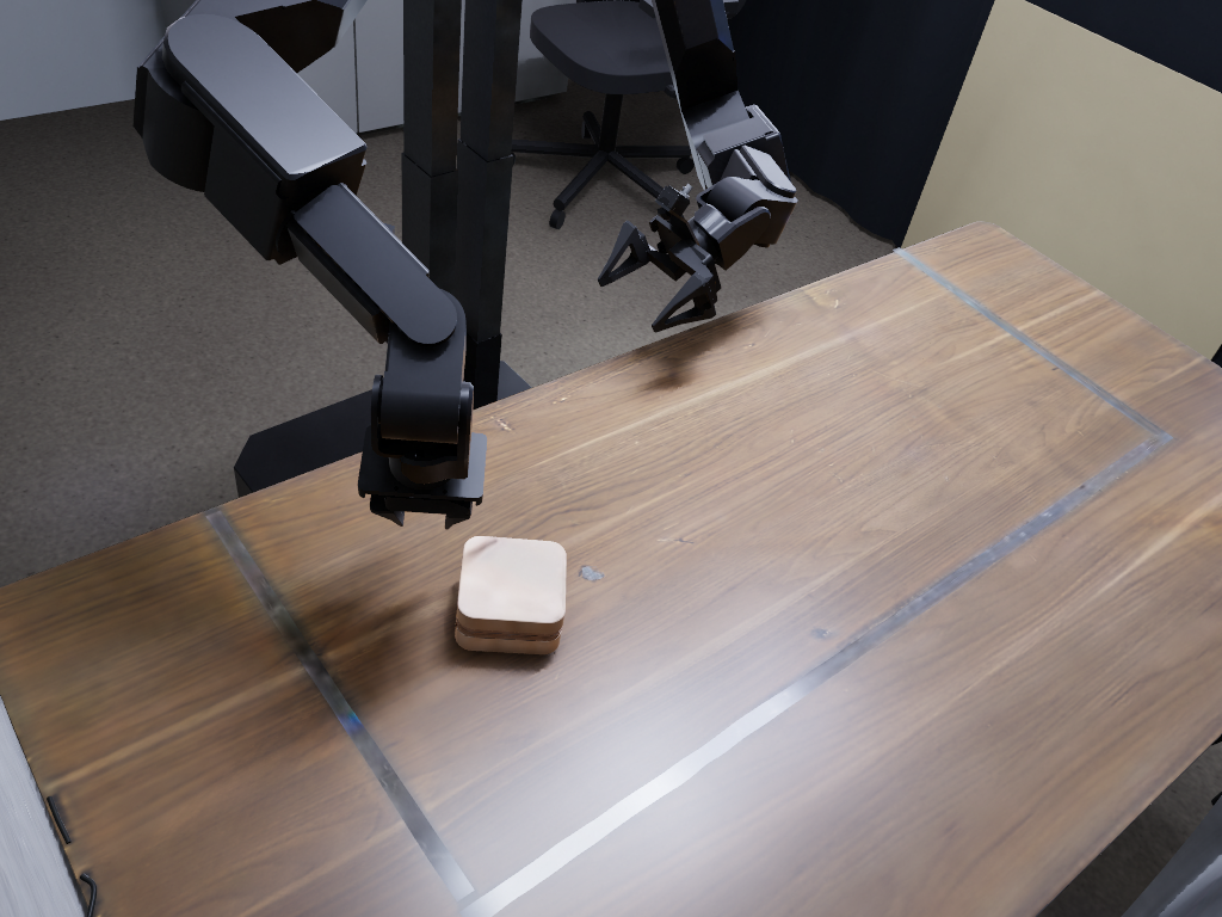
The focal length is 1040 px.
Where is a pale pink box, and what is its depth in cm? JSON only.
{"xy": [522, 604], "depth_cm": 93.5}
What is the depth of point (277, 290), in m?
2.707
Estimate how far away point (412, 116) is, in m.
1.411
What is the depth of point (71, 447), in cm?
222.7
